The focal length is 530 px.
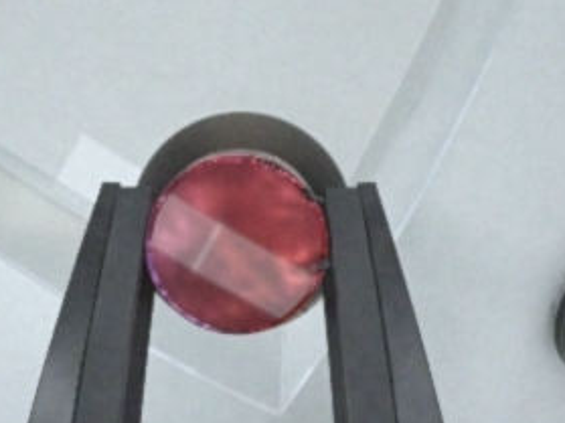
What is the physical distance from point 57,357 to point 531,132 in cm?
25.5

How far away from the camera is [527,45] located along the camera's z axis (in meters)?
0.258

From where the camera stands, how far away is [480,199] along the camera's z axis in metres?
0.263

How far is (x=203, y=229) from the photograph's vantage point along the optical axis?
106 mm

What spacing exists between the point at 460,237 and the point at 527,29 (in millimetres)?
119

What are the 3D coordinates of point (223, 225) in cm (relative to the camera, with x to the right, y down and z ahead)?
(-1.2, 0.3, 10.6)

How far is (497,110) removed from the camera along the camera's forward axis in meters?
0.260

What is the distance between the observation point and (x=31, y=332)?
253 mm

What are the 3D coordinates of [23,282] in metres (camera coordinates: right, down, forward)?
(-0.133, 0.039, 0.251)

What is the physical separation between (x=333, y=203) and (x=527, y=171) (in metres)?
0.191

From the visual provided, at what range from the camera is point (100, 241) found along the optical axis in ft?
0.345

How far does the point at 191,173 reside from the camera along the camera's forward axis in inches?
4.14

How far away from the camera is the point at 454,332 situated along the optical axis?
268 millimetres

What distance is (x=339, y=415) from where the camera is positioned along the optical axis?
10.0 cm

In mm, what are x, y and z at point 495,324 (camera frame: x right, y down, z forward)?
(115, 63, 269)

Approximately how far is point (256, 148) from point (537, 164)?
19.3 cm
